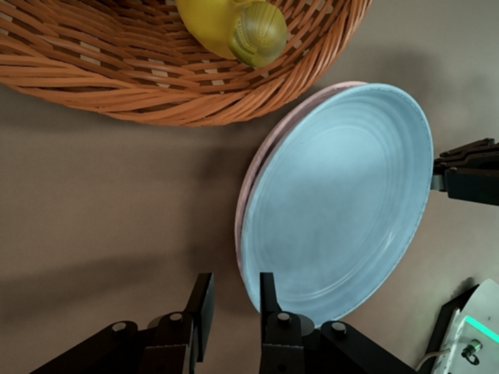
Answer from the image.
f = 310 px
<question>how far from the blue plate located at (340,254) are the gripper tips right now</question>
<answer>6.2 inches</answer>
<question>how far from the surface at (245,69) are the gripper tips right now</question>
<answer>4.3 inches</answer>
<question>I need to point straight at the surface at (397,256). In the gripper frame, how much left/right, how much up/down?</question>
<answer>right 5.8 inches and down 1.5 inches</answer>
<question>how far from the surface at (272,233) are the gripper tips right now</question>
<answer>3.2 inches</answer>
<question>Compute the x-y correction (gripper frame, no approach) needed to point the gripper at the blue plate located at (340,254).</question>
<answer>right 3.5 inches and down 1.2 inches</answer>
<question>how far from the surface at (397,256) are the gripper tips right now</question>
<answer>8.1 inches</answer>
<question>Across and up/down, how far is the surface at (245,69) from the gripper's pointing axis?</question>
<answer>right 0.2 inches and up 4.3 inches</answer>
